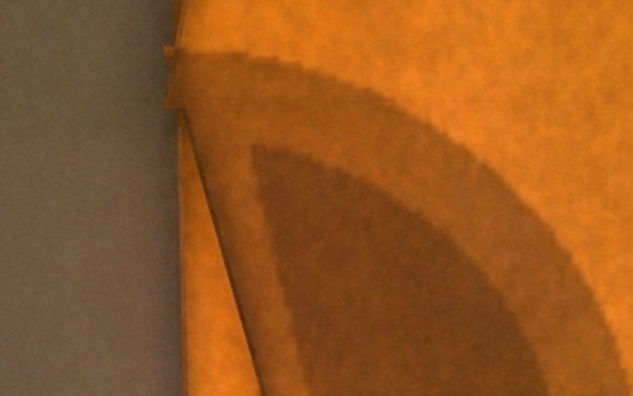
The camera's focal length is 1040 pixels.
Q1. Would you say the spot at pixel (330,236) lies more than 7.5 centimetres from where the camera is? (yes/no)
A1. Yes

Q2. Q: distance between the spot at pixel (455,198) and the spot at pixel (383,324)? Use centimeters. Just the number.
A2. 3

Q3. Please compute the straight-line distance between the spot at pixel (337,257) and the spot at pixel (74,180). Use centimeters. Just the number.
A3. 5

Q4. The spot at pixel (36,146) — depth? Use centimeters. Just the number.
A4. 19

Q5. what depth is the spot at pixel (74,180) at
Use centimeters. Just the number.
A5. 19

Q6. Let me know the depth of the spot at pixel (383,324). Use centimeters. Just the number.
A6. 19

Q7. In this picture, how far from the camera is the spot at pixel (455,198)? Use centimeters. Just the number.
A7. 18

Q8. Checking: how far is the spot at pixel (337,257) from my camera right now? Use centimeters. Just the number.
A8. 18

